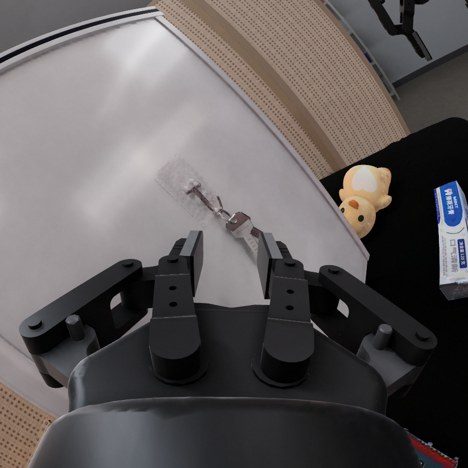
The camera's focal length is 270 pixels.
Would lining up on the clear adhesive hook located at (x=186, y=179) mean heading right? Yes or no?
Answer:
no
What two moves in the plane normal to the approach direction would put the TCP in line with the surface at (x=391, y=271)?
Answer:
right by 308 millimeters, down by 154 millimeters
Figure out if the end effector must move up or down in its own image frame to point at the clear adhesive hook located at (x=186, y=179).
Answer:
up
Is the silver keys located at (x=237, y=228) positioned less than 40 millimeters from the arm's fingertips? Yes or no?
Answer:
no
From the end effector's own viewpoint, up or down to point at the surface at (x=446, y=341)?
Answer:
down
The surface at (x=310, y=252): how do the jaws need to move on all three axes to get there?
Answer:
right by 98 millimeters, down by 68 millimeters, forward by 151 millimeters
Lateral shift needed to align the end effector with the surface at (x=446, y=341)?
Answer:
right by 314 millimeters
